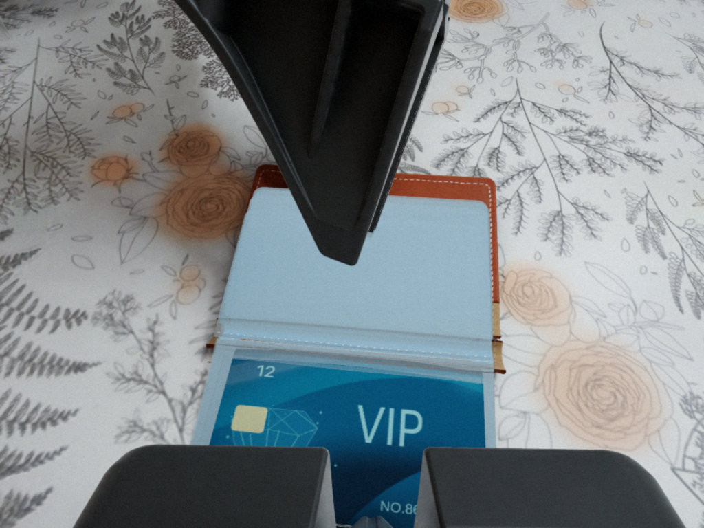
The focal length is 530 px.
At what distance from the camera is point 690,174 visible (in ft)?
0.795

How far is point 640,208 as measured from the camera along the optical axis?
9.06 inches

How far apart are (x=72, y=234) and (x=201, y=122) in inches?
3.38

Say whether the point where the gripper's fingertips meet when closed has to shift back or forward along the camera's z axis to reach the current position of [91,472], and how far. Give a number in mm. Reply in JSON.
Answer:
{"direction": "forward", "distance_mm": 19}

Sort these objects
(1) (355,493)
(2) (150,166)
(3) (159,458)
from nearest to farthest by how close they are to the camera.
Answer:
(3) (159,458) → (1) (355,493) → (2) (150,166)

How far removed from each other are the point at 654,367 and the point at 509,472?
0.167 metres

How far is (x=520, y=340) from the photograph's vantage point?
19.3 cm

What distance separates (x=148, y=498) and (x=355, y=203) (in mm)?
128

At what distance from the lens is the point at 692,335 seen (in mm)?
192

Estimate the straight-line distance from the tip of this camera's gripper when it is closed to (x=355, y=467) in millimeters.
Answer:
18

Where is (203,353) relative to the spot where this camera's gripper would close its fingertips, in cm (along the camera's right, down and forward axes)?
(-5.9, -4.2, 4.3)

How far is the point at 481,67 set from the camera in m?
0.298

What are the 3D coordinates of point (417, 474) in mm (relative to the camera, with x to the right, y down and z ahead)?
(20, 63, 161)

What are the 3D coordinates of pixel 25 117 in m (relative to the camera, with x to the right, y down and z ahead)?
(-0.171, -0.077, 0.281)

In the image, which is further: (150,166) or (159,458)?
(150,166)

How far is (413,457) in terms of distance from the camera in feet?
0.537

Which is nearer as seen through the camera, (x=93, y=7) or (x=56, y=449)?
(x=56, y=449)

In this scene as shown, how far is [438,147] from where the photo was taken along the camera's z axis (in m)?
0.258

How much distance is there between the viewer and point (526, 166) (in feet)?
0.814

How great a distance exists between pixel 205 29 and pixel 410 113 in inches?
3.19

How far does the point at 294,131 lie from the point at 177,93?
0.159 meters

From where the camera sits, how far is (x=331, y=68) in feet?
0.478

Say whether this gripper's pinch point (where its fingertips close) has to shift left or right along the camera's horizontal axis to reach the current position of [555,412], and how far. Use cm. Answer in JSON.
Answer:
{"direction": "right", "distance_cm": 6.2}

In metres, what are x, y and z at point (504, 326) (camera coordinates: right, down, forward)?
(0.056, 0.023, 0.196)

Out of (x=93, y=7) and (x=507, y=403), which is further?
(x=93, y=7)

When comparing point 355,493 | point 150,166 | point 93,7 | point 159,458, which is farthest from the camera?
point 93,7

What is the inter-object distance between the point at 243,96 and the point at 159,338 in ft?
0.313
